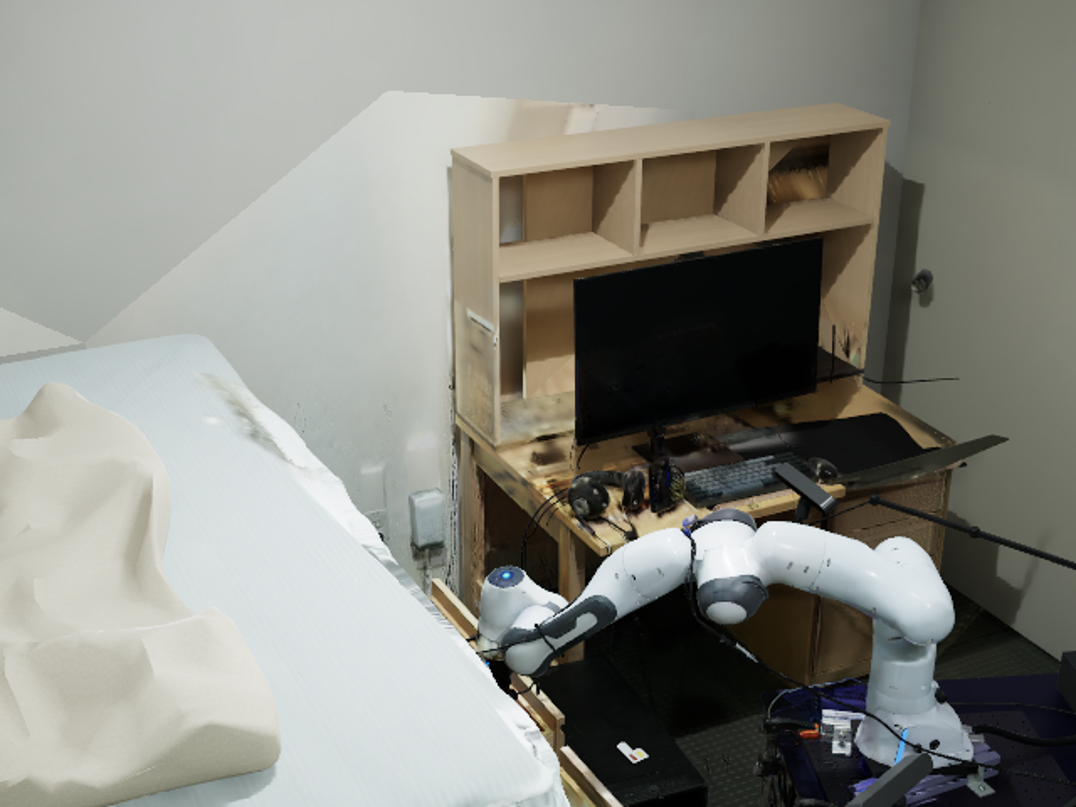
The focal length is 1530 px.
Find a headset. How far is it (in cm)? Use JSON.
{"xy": [585, 496], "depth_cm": 365.1}
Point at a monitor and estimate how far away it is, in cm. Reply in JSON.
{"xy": [733, 333], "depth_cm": 392.1}
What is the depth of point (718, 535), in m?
2.68
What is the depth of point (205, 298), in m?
3.86
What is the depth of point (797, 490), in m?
3.18
